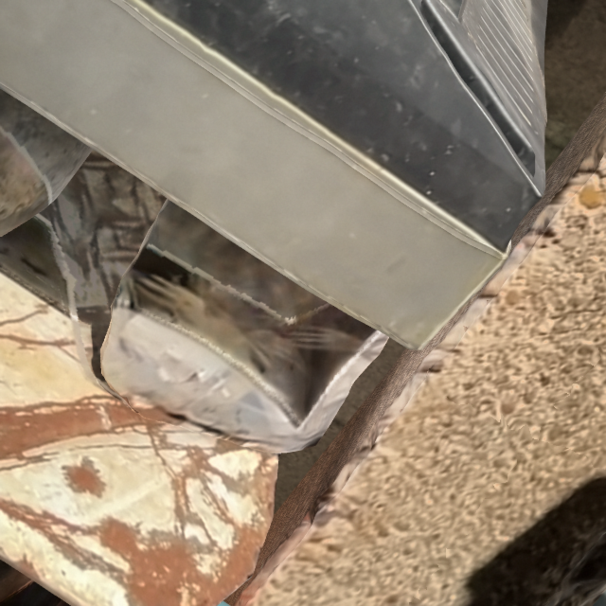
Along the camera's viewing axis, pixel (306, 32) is 26.2in out.
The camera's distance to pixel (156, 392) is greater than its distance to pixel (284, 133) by 7.4in.
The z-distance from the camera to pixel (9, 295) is 35.2in.
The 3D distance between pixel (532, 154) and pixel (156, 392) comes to 11.8in.
